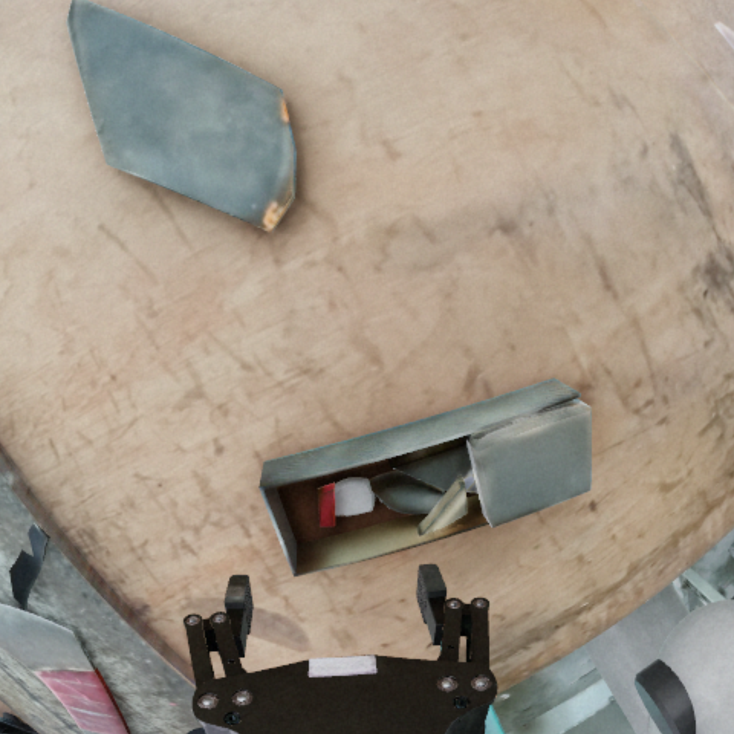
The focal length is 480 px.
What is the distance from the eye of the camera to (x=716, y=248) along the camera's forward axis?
10.28 inches

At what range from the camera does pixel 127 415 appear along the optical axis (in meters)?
0.240

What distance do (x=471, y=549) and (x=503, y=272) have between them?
17.0 centimetres

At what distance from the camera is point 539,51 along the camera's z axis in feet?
0.717

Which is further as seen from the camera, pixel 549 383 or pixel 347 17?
pixel 549 383

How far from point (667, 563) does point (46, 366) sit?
466 mm

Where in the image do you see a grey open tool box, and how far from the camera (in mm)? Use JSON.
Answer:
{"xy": [294, 516], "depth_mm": 264}

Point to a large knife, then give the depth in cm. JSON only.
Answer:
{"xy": [35, 633], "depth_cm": 25.0}

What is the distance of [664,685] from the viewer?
1.007 feet

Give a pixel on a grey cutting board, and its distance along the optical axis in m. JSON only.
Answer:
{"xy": [98, 624], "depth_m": 0.258}

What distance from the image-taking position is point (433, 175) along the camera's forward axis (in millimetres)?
230

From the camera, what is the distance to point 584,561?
0.306 m

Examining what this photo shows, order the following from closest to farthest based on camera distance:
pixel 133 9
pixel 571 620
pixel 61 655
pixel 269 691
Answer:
1. pixel 269 691
2. pixel 133 9
3. pixel 61 655
4. pixel 571 620

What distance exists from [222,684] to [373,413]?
16.2 centimetres

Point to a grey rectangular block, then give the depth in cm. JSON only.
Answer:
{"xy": [522, 476], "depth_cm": 23.3}

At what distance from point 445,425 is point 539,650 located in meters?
0.236

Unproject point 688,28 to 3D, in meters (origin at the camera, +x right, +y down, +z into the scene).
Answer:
(0.229, -0.226, 0.222)

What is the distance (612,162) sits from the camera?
239 millimetres

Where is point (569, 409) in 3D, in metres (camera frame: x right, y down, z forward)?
(0.104, 0.022, 0.233)

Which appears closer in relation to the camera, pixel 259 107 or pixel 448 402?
pixel 259 107

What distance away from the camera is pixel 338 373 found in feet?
0.817
